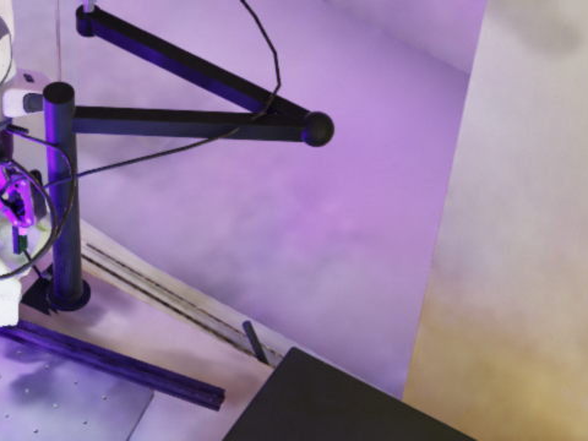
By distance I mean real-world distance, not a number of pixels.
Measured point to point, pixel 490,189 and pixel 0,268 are 0.59 m apart.
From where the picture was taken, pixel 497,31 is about 1.86 m away.
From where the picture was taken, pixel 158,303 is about 2.92 m away.
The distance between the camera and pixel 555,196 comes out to 1.98 m.
